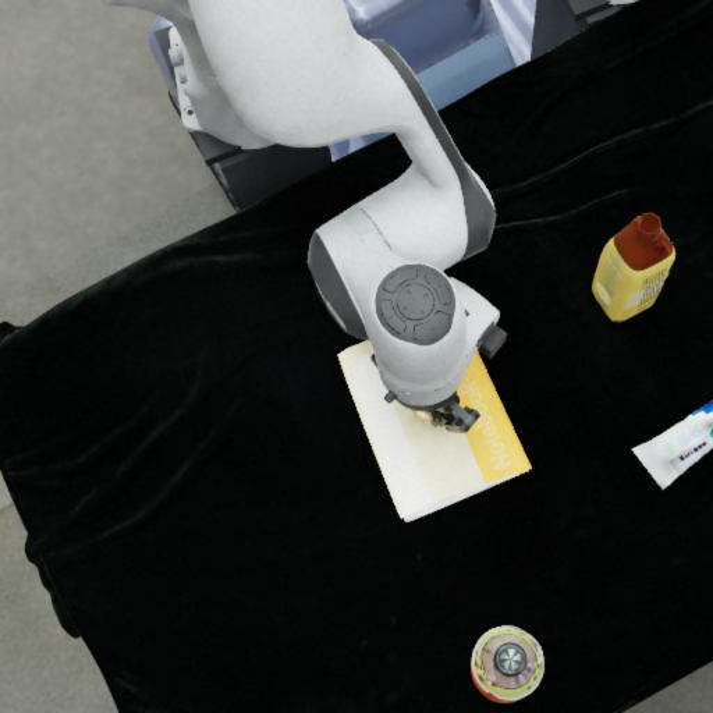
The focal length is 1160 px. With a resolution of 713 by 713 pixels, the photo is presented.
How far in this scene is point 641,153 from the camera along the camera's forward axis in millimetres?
1400

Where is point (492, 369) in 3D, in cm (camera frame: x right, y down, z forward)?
(15.7, 1.5, 133.3)

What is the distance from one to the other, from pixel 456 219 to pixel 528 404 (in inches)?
13.52

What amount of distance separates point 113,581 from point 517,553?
451 millimetres

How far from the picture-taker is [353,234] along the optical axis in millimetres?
1037

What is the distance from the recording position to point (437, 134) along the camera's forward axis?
975mm

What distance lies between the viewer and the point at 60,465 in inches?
52.83

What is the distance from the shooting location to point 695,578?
124.2cm

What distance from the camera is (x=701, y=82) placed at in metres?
1.42

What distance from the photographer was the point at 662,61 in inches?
56.53

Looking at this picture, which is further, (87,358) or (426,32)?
(426,32)

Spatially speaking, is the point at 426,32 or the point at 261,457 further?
the point at 426,32

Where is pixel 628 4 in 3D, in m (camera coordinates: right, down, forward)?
(0.346, -0.447, 1.467)

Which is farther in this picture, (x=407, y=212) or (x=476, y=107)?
(x=476, y=107)

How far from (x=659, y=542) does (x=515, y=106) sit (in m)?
0.56

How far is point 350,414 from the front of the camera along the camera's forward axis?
133.1cm

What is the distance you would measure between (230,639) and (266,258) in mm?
451

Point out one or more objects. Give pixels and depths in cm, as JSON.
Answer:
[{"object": "yellow bottle", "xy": [646, 265], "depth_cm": 118.6}]
